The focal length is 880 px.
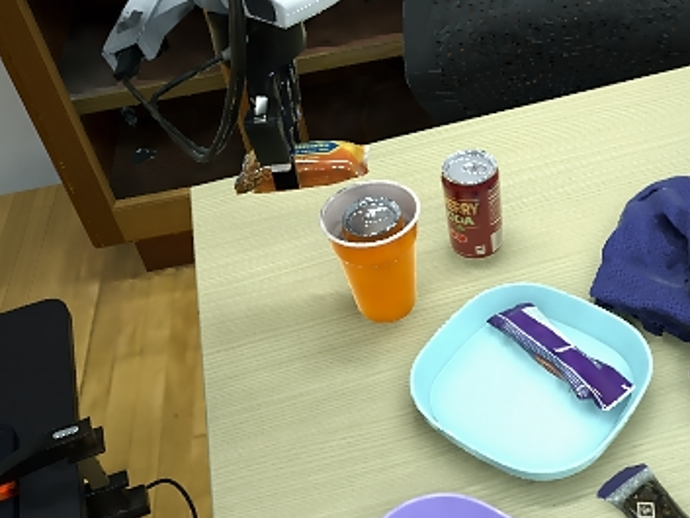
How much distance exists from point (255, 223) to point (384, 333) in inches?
9.32

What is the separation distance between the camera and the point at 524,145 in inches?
40.47

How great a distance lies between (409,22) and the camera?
49.52 inches

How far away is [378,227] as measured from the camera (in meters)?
0.795

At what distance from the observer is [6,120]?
227.6 cm

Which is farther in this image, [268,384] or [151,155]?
[268,384]

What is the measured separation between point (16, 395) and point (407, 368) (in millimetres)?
336

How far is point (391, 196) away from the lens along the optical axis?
2.735ft

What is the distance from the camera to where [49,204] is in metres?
2.358

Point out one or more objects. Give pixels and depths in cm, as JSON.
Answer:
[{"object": "orange granola bar", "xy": [319, 167], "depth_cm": 78.5}, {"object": "dark red soda can", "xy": [485, 239], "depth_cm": 87.4}, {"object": "purple snack bar", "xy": [524, 331], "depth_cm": 78.0}, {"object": "light blue plate", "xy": [546, 427], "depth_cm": 73.3}, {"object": "dark gray chair", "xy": [438, 100], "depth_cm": 135.0}, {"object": "orange cup", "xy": [380, 276], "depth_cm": 80.5}]

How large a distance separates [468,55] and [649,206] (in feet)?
1.707

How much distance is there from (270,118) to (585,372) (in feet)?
1.096

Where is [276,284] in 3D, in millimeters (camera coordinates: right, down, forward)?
(-70, 26, 927)

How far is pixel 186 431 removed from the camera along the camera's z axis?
68.02 inches

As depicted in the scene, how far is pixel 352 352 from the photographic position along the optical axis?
839 mm

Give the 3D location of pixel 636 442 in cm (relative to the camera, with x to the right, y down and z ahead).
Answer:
(23.7, 15.0, 71.2)
